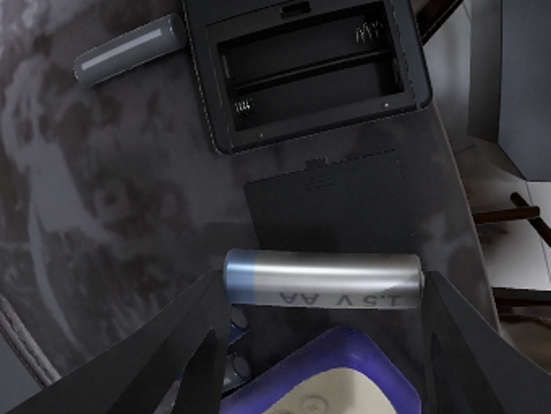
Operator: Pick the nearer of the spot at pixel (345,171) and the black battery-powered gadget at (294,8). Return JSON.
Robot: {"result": "black battery-powered gadget at (294,8)"}
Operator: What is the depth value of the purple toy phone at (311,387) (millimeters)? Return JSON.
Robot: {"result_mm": 159}
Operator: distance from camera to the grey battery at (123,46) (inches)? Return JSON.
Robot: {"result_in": 5.9}
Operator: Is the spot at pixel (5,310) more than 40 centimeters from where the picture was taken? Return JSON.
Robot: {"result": false}
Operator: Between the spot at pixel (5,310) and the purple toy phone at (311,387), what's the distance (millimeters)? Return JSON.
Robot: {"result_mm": 186}
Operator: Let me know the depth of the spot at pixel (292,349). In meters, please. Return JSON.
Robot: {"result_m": 0.182}
